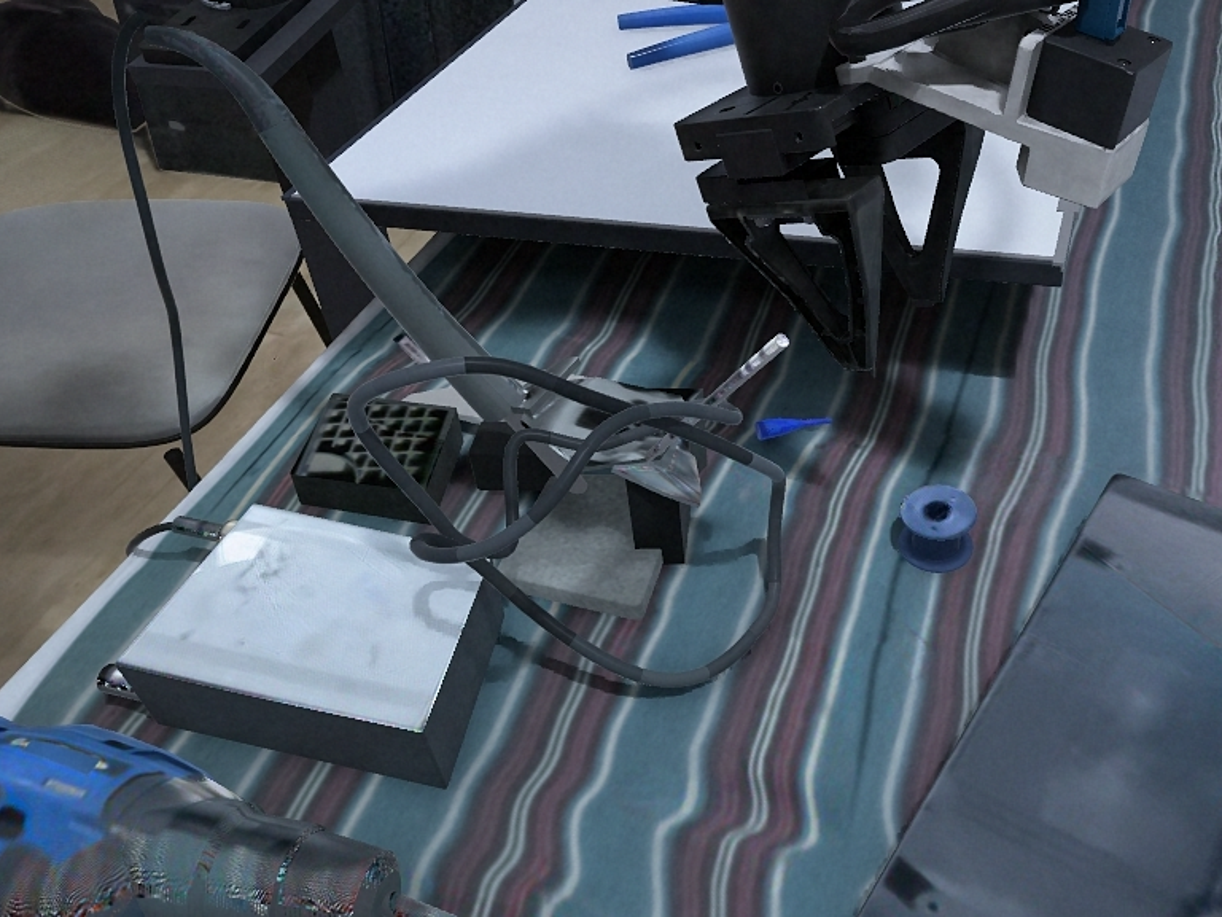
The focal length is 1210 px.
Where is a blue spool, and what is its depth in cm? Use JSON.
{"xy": [928, 521], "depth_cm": 47.3}
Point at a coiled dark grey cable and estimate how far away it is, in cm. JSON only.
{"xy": [726, 413], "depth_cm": 40.6}
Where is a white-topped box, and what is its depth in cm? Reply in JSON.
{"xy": [325, 629], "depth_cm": 41.4}
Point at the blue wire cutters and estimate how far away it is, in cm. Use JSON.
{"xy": [681, 16], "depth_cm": 72.1}
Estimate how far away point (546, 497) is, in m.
0.355
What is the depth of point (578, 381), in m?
0.484
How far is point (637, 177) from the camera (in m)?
0.579
